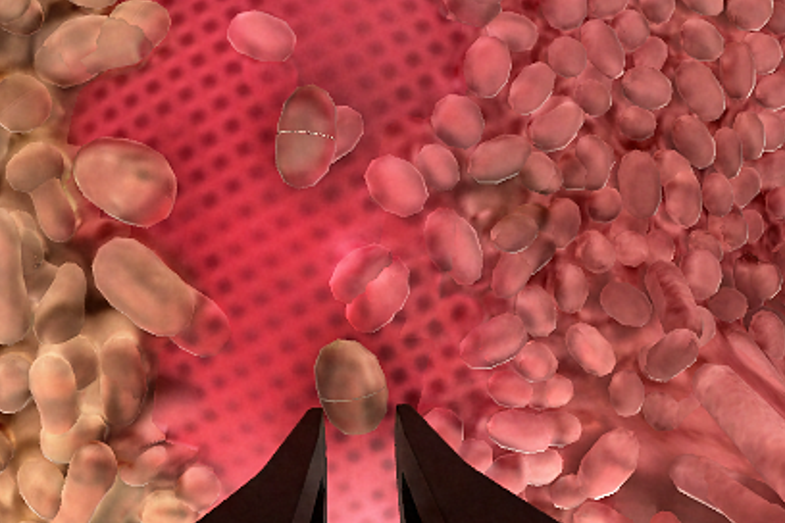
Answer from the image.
[request] how wide would u say the tan peanut located at 343,373 is
Tell me briefly.
[reply] I'd say 12 mm.
